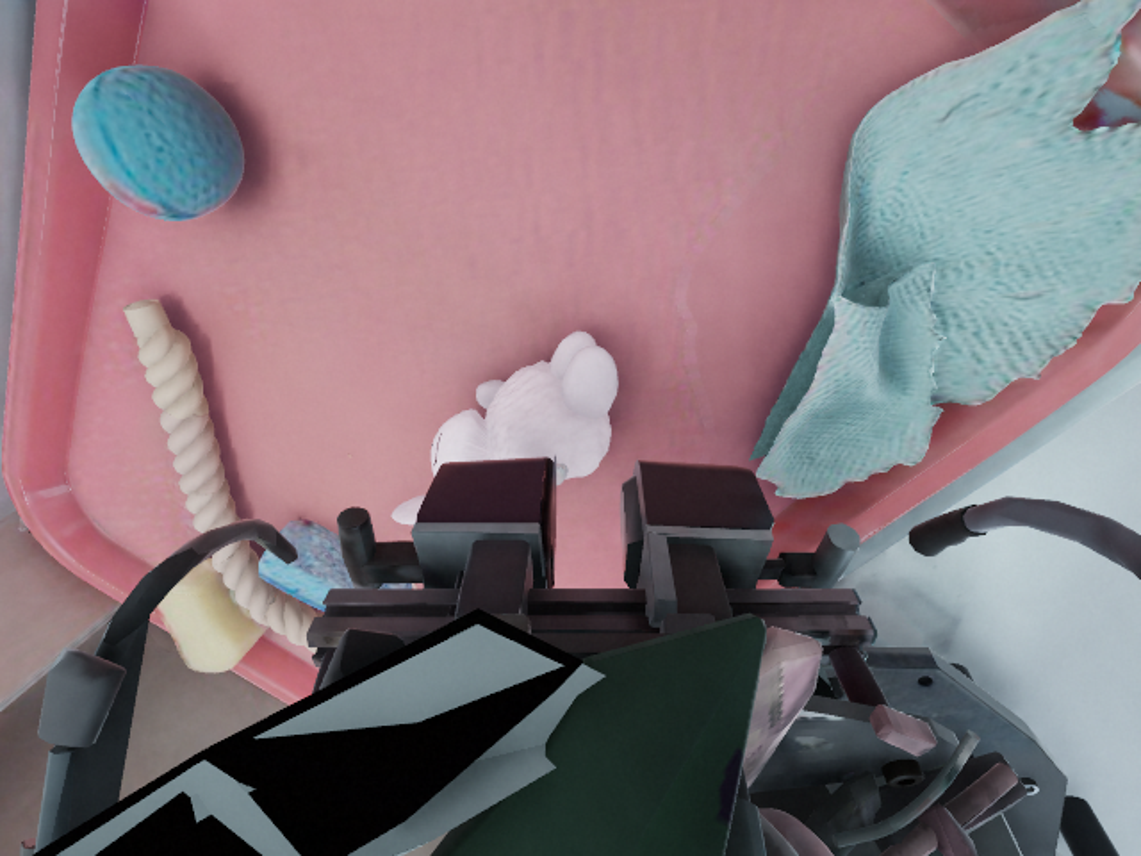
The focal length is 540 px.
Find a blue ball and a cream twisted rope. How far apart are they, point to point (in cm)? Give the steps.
Blue ball: pixel (189, 150), depth: about 15.3 cm
Cream twisted rope: pixel (198, 441), depth: about 22.8 cm
Gap in the image plane: about 9.7 cm
Depth gap = 22.8 - 15.3 = 7.5 cm
Straight-line distance = sqrt(gap in the image plane^2 + depth gap^2) = sqrt(9.7^2 + 7.5^2) = 12.3 cm
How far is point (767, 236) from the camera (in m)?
0.162
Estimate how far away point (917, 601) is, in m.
0.239
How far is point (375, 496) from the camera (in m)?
0.241
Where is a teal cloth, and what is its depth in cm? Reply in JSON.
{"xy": [952, 220], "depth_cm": 14.9}
